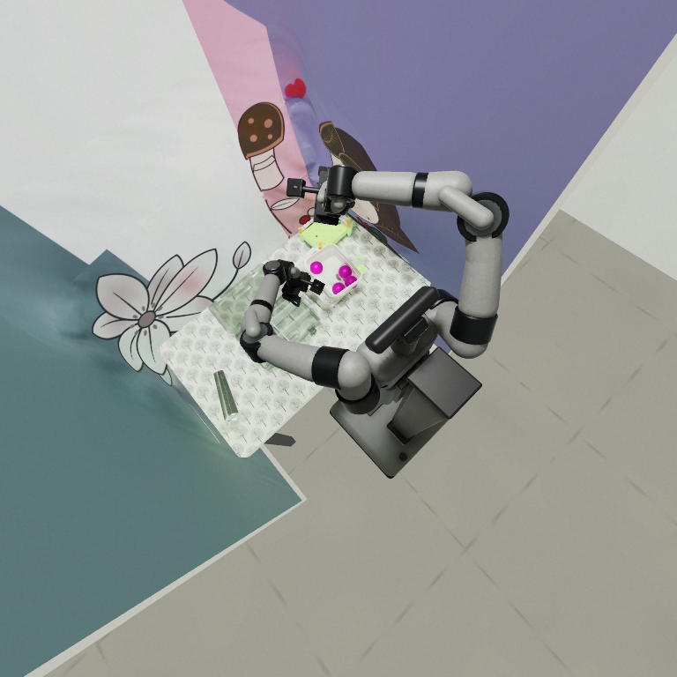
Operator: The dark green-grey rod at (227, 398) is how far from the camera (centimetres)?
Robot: around 122.4 cm
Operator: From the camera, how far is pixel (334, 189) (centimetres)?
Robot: around 65.6 cm
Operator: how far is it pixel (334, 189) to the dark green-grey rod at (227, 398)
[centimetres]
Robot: around 87.0 cm
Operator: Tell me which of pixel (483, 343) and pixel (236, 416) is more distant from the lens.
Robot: pixel (236, 416)
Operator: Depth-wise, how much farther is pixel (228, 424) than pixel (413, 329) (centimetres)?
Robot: around 55.0 cm
